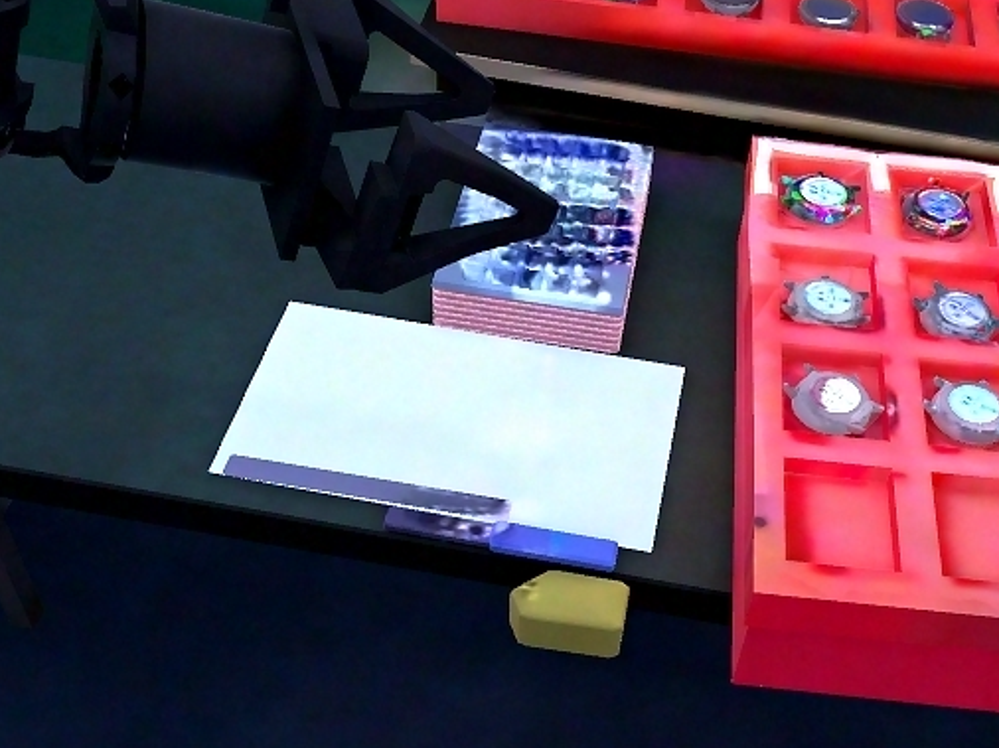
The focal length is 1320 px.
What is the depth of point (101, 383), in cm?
78.9
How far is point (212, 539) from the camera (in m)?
1.694
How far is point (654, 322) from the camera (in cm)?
85.7
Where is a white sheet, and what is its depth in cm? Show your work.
Pixel: (591, 450)
Endpoints: (251, 384), (666, 459)
Size in pixels = √((666 − 251)² + (459 − 384)²) = 422 px
Real size ≈ 25.4 cm
Depth = focal length × real size ÷ size in pixels = 1320 × 25.4 ÷ 422 = 79.5 cm
